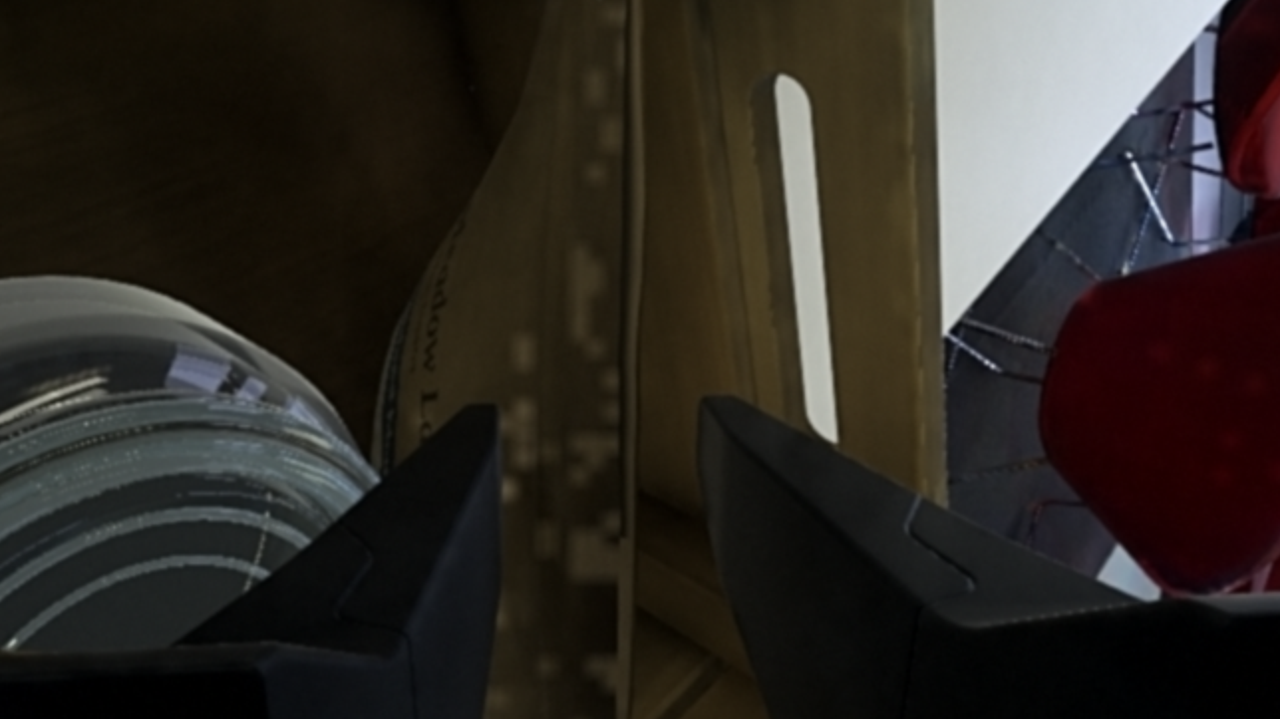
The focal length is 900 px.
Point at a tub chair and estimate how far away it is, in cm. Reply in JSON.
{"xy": [1255, 398], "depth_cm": 145.7}
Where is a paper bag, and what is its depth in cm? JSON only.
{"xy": [563, 275], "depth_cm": 12.0}
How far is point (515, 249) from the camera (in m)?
0.140
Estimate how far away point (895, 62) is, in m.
0.159
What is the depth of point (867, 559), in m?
0.067
